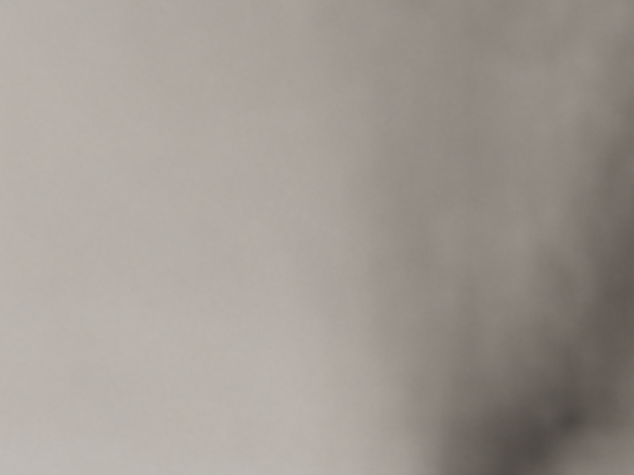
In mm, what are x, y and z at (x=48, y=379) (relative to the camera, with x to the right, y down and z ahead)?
(-34, 18, 177)

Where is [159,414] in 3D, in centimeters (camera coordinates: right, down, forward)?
(-2.0, 2.2, 17.6)

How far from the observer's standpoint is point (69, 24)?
17.4 centimetres

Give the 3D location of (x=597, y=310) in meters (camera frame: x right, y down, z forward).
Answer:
(0.034, 0.009, 0.170)

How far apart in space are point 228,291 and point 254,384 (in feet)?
0.039

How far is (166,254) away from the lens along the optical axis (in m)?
0.175

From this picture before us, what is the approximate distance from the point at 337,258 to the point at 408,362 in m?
0.016

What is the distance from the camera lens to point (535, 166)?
0.556ft

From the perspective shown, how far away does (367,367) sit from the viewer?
173 mm

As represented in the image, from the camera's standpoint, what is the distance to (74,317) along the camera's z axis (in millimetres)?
176

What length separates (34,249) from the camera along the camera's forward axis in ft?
0.578

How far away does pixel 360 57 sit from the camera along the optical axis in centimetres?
17.0

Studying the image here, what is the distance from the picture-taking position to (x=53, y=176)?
0.175 metres

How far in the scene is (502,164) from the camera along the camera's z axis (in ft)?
0.557
